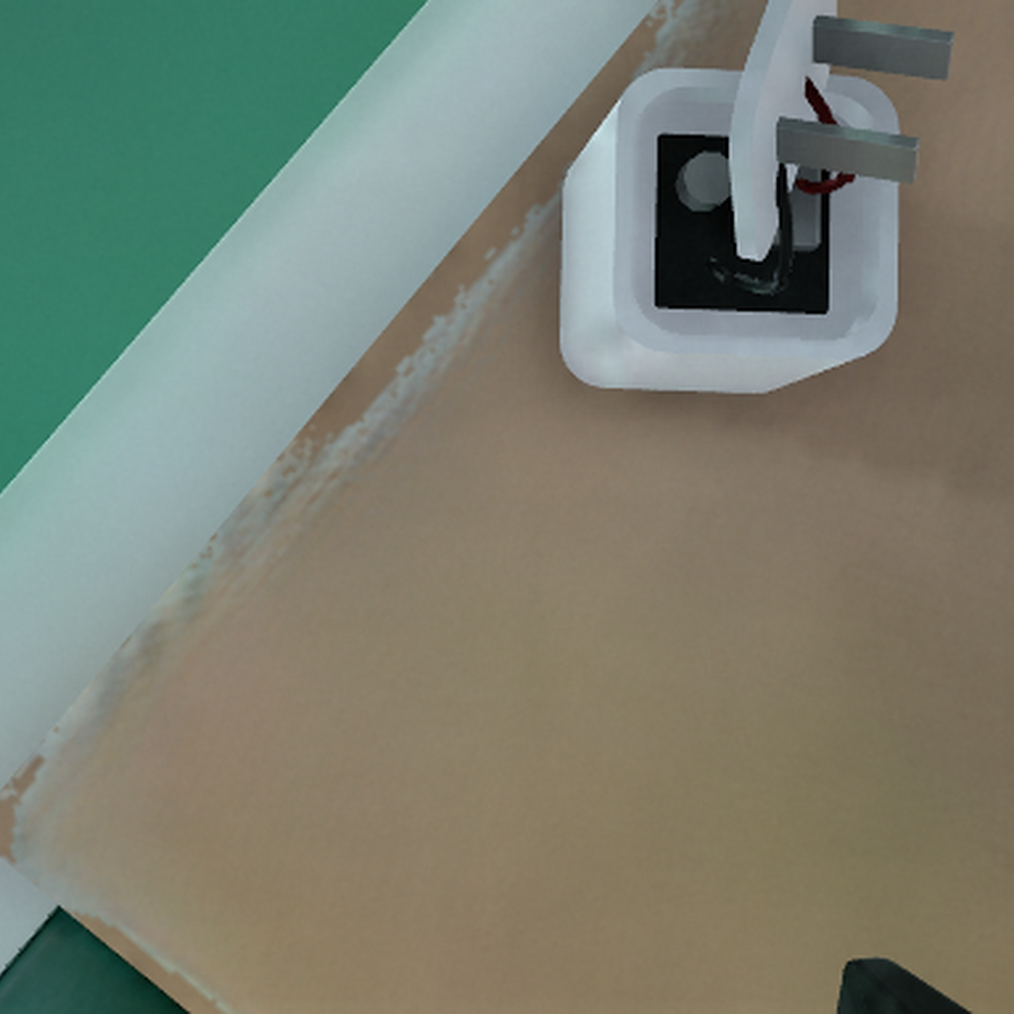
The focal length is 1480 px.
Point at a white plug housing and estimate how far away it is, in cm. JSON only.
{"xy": [730, 212], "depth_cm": 16.7}
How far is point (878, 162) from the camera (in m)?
0.140
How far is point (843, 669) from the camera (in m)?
0.192
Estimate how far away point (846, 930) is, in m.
0.190
